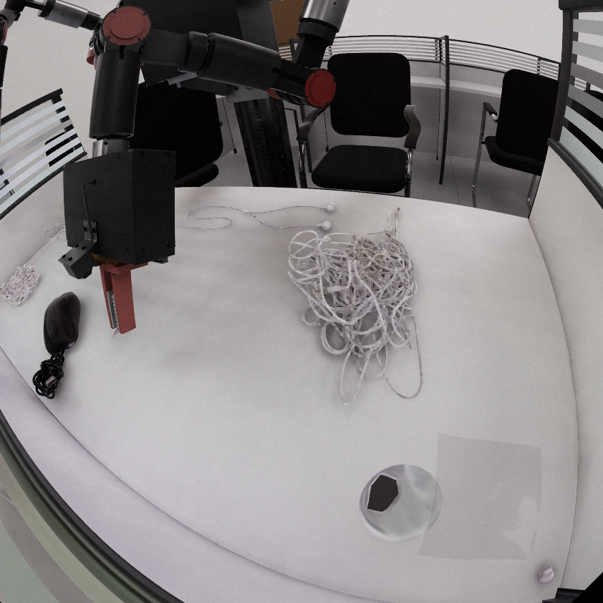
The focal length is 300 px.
### Straight-line distance, the point at (288, 71) to the black computer mouse at (63, 336) (inches)? Reply in plain English.
That's roughly 18.2 inches.

### Which is further into the scene, the point at (193, 183) or the flat round disc at (402, 521)? Reply in plain English.
That's the point at (193, 183).

### From the camera, how far is the point at (67, 517) (inches)? Reply in plain English.
The point at (67, 517) sits about 2.8 inches away.

### Camera-to-translucent rectangular sheet at (468, 511) range (inches)? Reply in plain English.
6.2 inches, roughly.

### If you measured straight from the translucent rectangular sheet at (468, 511) to the flat round disc at (402, 521) with a ruler, what would you get (inches)? Reply in plain English.
I get 2.0 inches.

